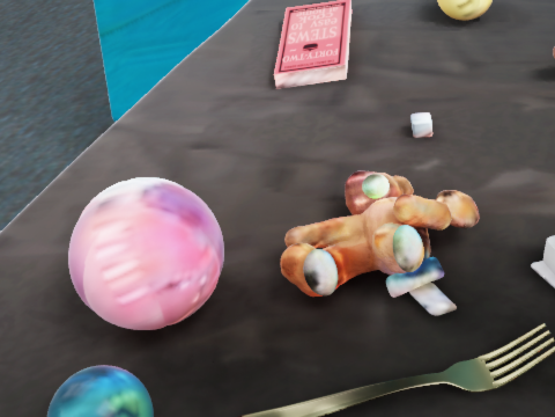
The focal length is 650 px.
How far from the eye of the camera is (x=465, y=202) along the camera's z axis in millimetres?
483

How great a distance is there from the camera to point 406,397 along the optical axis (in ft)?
1.34

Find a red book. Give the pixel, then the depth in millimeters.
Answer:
(312,57), 720 millimeters

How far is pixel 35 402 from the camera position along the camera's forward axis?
1.468 feet

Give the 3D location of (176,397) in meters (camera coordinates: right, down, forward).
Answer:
(-0.068, 0.127, 0.434)

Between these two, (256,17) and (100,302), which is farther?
(256,17)

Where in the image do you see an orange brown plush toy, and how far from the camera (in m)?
(399, 247), 0.436 m

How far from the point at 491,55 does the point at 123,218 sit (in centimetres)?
46.3

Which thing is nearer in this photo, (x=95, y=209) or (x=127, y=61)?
(x=95, y=209)

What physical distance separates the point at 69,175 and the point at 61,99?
1.42 meters

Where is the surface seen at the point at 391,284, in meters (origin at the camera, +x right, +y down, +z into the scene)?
(0.080, 0.054, 0.461)

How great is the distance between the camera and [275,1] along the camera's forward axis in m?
0.89

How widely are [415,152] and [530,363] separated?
0.805 feet

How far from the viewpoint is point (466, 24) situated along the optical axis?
0.76 metres

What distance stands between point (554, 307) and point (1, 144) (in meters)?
1.69

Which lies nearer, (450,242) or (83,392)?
(83,392)

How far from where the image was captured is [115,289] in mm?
418

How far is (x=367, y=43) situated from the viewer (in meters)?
0.76

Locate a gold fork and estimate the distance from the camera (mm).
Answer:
[478,373], 412 mm

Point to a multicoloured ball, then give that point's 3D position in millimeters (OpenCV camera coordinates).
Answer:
[149,238], at (-83, 19, 418)

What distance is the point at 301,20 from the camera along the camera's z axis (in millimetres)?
793
